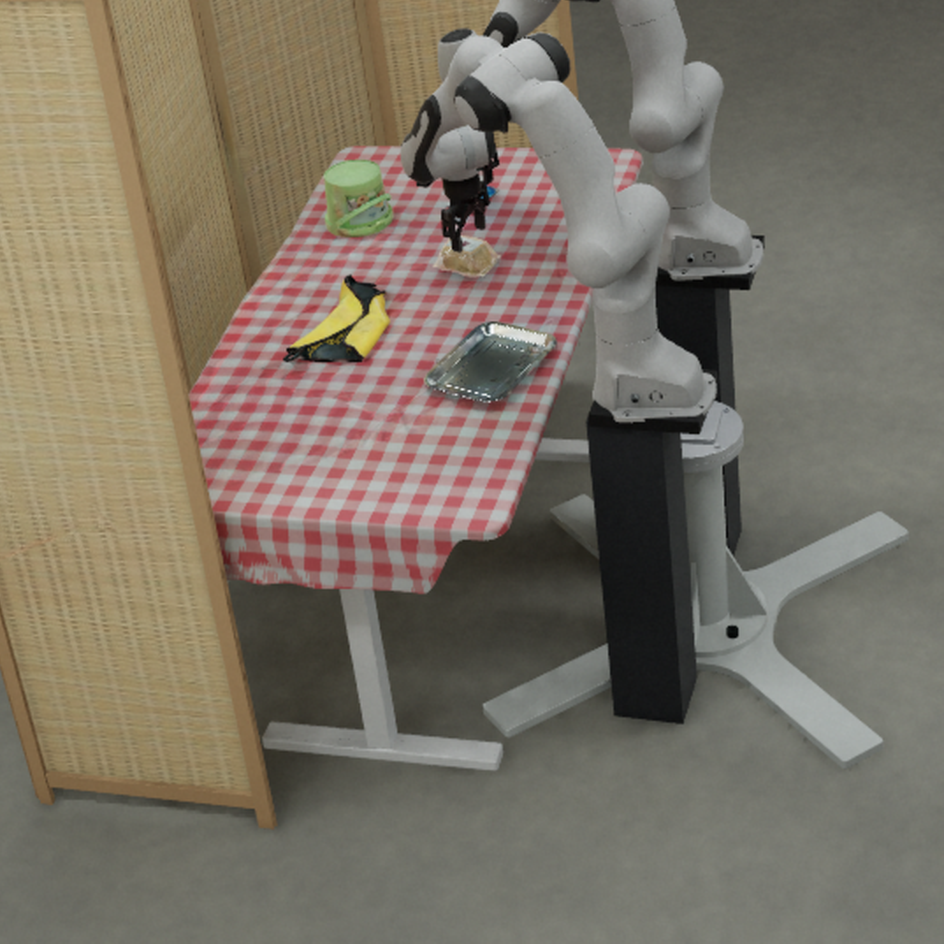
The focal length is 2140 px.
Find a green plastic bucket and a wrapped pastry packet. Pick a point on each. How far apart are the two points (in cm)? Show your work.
Green plastic bucket: pixel (347, 183), depth ≈ 456.4 cm
Wrapped pastry packet: pixel (484, 259), depth ≈ 440.1 cm
Offset across the image ≈ 33.1 cm
Depth offset = 456.4 - 440.1 = 16.3 cm
Straight-line distance = √(offset across the image² + depth offset²) = √(33.1² + 16.3²) = 36.9 cm
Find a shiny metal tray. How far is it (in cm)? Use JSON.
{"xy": [500, 371], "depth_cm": 407.9}
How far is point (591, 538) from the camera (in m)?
4.755
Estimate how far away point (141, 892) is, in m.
4.059
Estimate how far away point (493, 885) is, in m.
3.957
